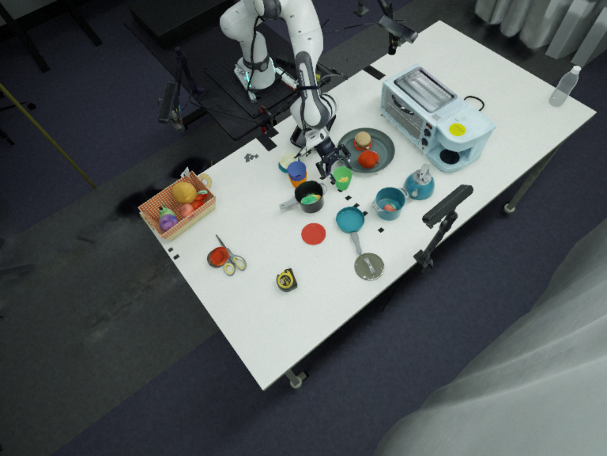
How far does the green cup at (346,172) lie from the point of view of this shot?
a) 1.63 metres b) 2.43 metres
a

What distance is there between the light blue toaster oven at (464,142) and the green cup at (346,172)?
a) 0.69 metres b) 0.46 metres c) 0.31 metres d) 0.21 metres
b

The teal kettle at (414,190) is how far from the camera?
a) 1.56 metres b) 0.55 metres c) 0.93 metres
a

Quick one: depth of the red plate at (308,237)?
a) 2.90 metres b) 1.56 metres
b

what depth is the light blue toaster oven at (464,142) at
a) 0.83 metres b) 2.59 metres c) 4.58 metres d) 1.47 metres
d

